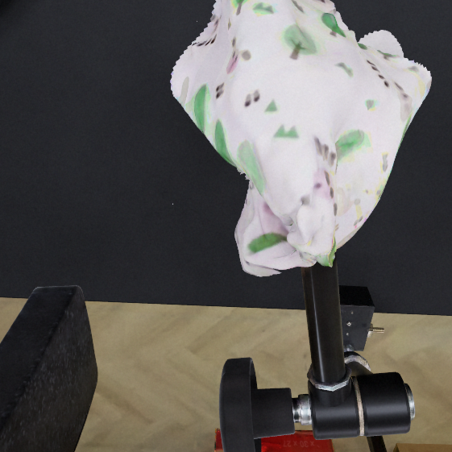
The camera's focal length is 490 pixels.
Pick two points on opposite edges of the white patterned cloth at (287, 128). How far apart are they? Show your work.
Real size ≈ 10.4 cm
Opposite edges: (171, 74), (389, 176)
Apparent size = sqrt((389 - 171)^2 + (176 - 74)^2) = 241 px
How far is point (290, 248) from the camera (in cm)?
20.3
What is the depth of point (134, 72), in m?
0.419
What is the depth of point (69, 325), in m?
0.075
